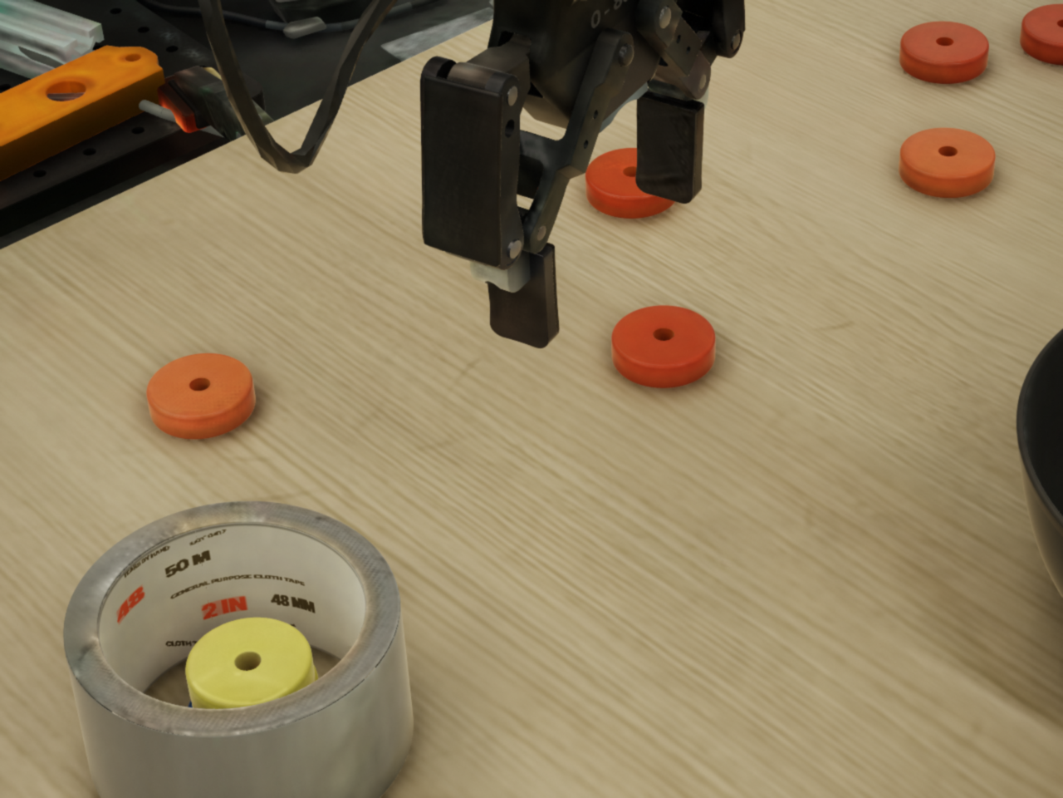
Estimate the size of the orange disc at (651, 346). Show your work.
Physical span ≈ 3.7 cm
Opposite edges: (611, 346), (715, 346)
Apparent span = 715 - 611 = 104 px
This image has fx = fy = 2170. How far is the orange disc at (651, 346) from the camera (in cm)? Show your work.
Distance from the camera = focal length × physical span / apparent span = 2170 × 3.7 / 104 = 77.2 cm
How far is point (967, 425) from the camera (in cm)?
73.5
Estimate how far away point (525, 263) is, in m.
0.643
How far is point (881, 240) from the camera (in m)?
0.822
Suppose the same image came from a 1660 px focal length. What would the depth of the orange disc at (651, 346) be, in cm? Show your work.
Distance from the camera = focal length × physical span / apparent span = 1660 × 3.7 / 104 = 59.1 cm
